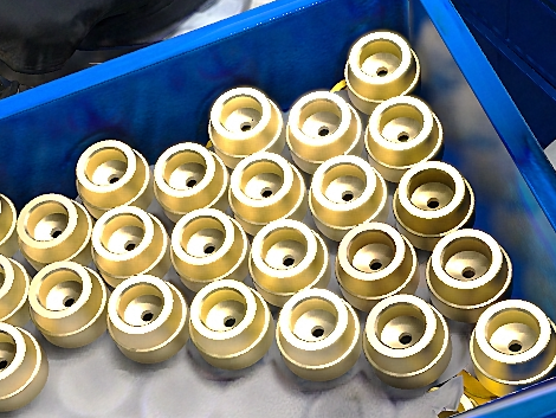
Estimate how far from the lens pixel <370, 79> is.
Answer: 52.1 centimeters
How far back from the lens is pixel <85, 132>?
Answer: 53.1 centimeters
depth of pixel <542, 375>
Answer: 43.1 centimeters
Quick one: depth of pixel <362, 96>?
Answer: 53.2 centimeters
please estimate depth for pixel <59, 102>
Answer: 51.0 centimeters
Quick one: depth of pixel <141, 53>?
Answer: 51.5 centimeters
